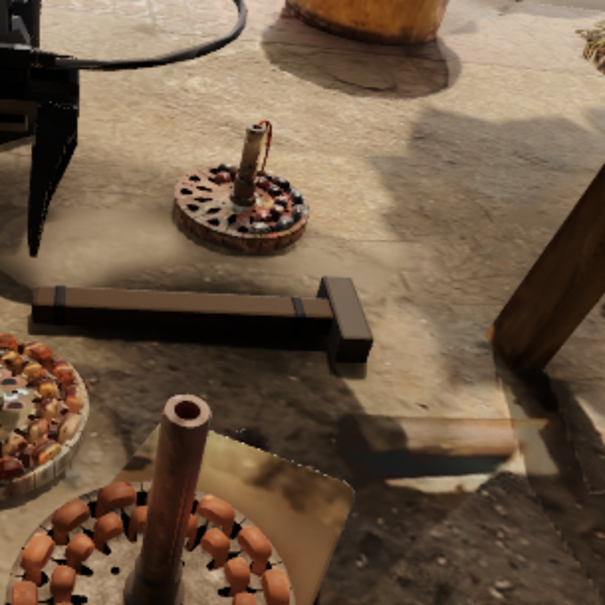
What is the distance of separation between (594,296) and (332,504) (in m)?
0.302

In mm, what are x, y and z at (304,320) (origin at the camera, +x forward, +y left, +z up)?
(612, 1, -15)

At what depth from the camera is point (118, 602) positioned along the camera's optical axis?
1.045 feet

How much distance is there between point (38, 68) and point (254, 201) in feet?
1.128

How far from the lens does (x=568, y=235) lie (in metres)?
0.602

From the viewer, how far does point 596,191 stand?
1.904 feet

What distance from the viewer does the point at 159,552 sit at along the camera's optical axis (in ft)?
0.959

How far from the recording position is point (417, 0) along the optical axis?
1168 mm

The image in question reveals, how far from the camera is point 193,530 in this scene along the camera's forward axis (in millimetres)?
353

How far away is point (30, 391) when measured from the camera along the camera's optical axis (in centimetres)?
49.5

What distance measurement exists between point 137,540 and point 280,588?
6.7cm

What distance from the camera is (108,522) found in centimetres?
34.0

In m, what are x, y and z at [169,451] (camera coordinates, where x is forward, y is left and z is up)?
(0.259, 0.045, -0.050)

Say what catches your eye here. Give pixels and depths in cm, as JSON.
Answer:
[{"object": "hammer", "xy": [72, 306], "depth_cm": 56.4}, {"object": "orange segmented disc", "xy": [159, 566], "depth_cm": 29.8}]
